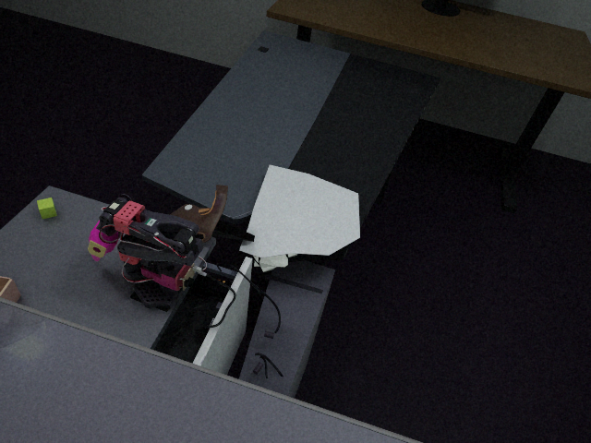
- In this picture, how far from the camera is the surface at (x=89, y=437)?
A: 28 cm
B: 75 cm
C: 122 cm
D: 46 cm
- D
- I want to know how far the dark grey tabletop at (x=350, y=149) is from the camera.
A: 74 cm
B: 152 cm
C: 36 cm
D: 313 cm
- B
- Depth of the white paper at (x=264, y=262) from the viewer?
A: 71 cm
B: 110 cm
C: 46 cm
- B
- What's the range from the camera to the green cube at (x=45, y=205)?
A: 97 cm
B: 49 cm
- A
